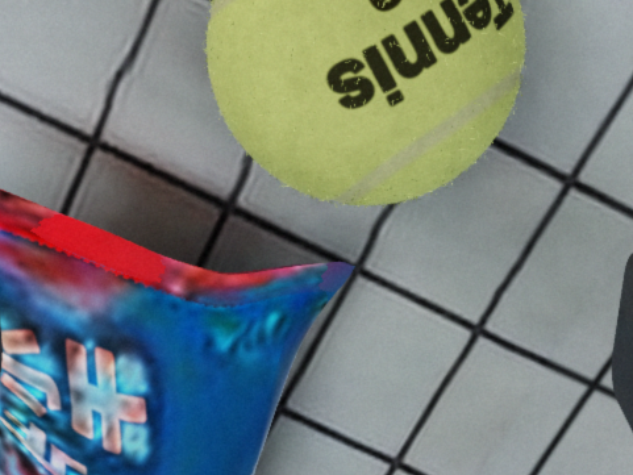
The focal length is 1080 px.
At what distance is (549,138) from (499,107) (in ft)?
0.205

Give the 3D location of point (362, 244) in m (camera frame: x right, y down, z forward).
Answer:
(0.012, 0.002, 0.286)

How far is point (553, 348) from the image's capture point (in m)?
0.298

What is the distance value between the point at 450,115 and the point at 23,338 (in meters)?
0.107

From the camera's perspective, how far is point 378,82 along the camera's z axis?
200mm

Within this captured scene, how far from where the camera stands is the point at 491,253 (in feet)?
0.940

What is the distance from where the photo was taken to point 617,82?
26.8 centimetres

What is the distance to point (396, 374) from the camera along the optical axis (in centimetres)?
30.2

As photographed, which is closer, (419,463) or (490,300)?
(490,300)

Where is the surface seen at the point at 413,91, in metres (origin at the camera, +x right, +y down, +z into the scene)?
(0.018, -0.027, 0.201)

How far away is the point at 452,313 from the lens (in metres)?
0.294

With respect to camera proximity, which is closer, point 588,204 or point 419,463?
point 588,204

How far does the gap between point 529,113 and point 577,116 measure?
12mm

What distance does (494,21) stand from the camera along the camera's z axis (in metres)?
0.207

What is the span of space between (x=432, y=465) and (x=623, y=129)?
4.39 inches

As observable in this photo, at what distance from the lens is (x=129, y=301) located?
9.59 inches

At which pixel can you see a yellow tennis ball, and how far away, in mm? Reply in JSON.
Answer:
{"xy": [412, 44], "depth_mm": 199}
